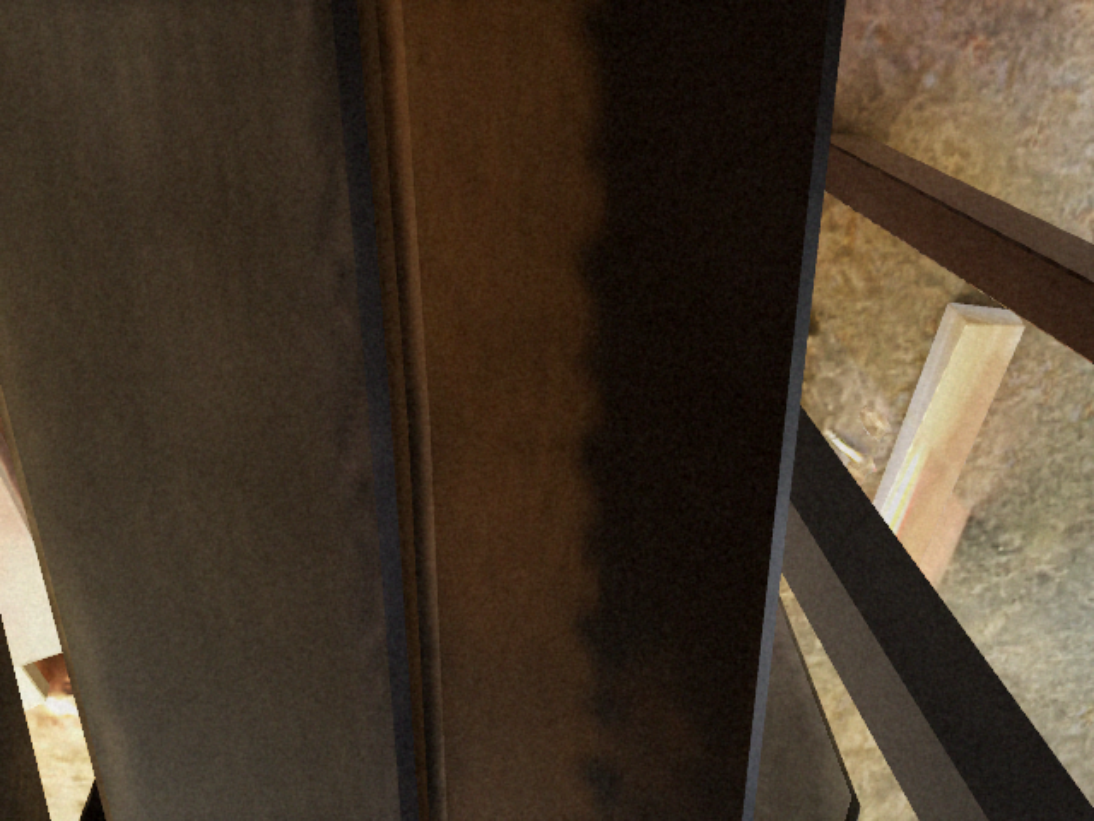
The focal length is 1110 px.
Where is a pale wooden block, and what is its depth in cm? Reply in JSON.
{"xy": [949, 389], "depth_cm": 102.0}
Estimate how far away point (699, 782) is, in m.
0.062
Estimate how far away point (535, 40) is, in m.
0.044
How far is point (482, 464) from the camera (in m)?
0.052
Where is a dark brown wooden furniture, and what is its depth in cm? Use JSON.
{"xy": [1004, 240], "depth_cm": 66.0}
